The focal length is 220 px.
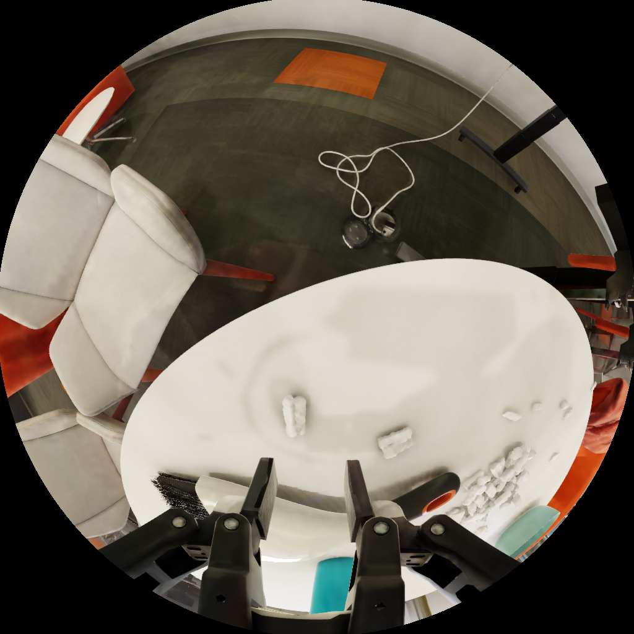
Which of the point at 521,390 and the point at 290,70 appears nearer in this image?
the point at 521,390

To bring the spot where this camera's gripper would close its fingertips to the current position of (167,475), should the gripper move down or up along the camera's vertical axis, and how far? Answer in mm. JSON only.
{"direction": "down", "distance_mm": 78}

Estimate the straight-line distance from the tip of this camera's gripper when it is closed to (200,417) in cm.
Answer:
10.1

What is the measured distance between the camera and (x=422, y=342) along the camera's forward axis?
0.14 metres

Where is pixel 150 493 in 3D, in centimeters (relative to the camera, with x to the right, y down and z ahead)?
(-20.6, 21.8, 15.3)

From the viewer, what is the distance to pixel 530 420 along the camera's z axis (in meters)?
0.15

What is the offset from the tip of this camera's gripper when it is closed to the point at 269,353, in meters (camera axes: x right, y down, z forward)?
(-0.027, -0.053, 0.049)

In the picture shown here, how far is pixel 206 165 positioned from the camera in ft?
2.71

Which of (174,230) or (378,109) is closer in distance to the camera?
(174,230)

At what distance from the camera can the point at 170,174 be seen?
82.6 cm

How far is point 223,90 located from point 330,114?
78.6 cm

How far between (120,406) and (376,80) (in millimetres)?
2201

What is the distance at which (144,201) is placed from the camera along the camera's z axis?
27.4 centimetres

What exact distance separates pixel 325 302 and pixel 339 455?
11.7 cm

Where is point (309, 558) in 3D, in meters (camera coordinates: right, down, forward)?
(-0.007, 0.234, 0.121)

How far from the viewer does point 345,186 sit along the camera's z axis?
84.5 centimetres

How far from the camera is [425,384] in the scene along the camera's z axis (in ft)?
0.47

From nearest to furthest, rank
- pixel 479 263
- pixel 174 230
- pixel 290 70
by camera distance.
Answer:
pixel 479 263 → pixel 174 230 → pixel 290 70

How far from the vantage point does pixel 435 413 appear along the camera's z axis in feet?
0.47

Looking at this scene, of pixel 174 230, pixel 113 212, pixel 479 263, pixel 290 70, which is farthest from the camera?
pixel 290 70

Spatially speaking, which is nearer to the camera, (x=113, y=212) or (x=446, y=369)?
(x=446, y=369)

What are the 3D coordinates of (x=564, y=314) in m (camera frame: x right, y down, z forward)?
(0.289, -0.003, 0.140)

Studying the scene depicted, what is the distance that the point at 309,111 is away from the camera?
31.78 inches

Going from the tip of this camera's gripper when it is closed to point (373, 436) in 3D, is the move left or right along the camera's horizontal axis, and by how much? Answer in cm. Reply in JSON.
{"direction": "right", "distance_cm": 4.6}

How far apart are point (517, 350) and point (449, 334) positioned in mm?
90

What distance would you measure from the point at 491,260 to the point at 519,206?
0.55 m

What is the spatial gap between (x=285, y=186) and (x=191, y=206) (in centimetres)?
46.5
